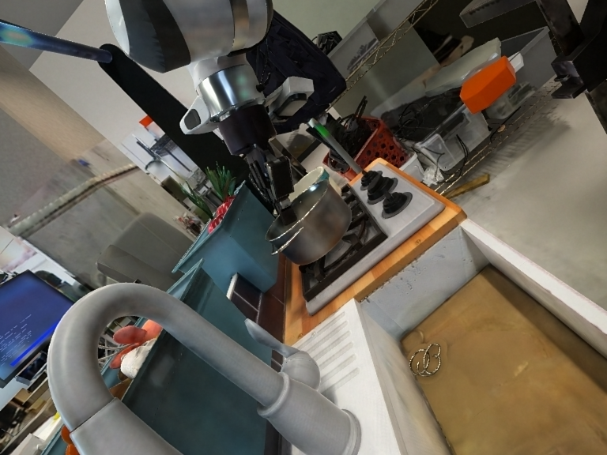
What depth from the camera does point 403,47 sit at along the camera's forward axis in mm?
1641

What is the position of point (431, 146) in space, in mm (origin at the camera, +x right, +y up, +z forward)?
(516, 325, 1362)

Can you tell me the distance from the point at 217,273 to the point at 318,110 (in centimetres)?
89.5

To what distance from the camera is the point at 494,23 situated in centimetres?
167.0

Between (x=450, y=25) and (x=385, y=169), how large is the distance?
1483mm

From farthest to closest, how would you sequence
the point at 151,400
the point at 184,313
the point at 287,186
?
1. the point at 287,186
2. the point at 184,313
3. the point at 151,400

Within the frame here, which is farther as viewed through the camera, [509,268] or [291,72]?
[291,72]

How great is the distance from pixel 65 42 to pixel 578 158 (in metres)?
1.410

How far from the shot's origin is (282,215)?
515 mm

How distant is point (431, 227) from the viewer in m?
0.402

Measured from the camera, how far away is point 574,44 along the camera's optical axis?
10.41 inches

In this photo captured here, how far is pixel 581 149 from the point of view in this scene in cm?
114.6

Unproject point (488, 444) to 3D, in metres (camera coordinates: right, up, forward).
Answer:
(0.157, -0.185, 0.289)

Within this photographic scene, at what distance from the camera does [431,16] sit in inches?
64.66

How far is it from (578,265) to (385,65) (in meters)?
1.234

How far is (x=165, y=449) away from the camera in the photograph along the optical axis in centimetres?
15.4

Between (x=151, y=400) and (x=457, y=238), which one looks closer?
(x=151, y=400)
